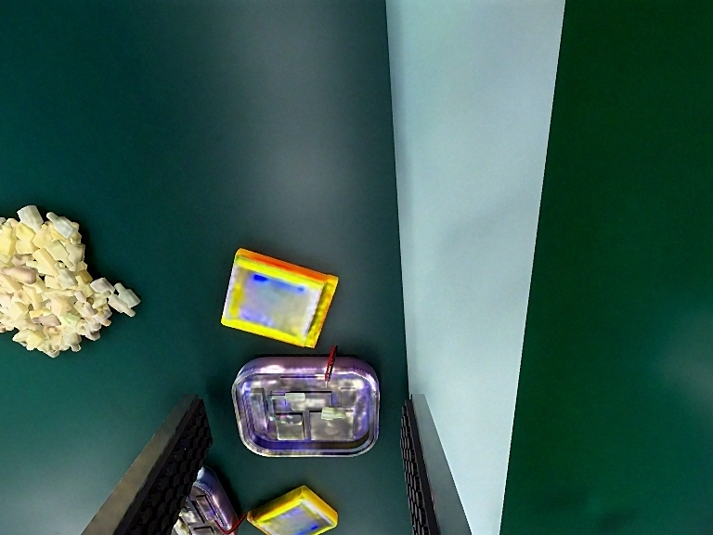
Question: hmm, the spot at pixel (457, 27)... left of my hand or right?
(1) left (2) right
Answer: 2

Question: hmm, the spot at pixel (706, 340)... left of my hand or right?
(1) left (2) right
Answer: 2

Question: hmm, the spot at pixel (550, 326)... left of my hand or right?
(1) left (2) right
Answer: 2

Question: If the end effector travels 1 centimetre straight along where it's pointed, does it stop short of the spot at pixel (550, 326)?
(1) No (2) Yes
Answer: 2

